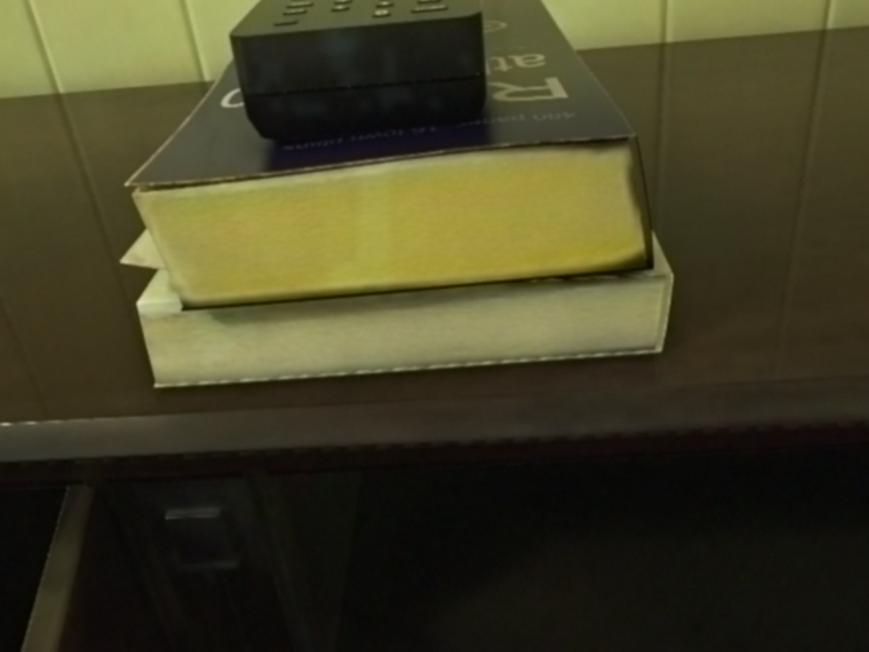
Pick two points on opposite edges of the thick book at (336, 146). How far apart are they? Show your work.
Real size ≈ 10.7 cm
Endpoints: (144, 164), (625, 120)
Size in the image = sqrt((625 - 144)^2 + (164 - 120)^2) = 483 px
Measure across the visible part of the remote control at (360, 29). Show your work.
Real size ≈ 5.4 cm
Endpoints: (229, 42), (482, 18)
Size in the image = sqrt((482 - 229)^2 + (42 - 18)^2) = 254 px
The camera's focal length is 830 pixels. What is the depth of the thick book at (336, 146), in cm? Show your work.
Distance from the camera = focal length * real size / size in the image = 830 * 10.7 / 483 = 18.4 cm
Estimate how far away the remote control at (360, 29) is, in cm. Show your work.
Distance from the camera = focal length * real size / size in the image = 830 * 5.4 / 254 = 17.6 cm
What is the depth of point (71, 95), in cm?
43.2
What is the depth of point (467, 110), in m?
0.183
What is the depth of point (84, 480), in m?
0.216
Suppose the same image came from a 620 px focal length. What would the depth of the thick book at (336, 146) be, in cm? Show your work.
Distance from the camera = focal length * real size / size in the image = 620 * 10.7 / 483 = 13.7 cm
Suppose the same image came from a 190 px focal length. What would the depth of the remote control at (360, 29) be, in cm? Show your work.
Distance from the camera = focal length * real size / size in the image = 190 * 5.4 / 254 = 4.0 cm
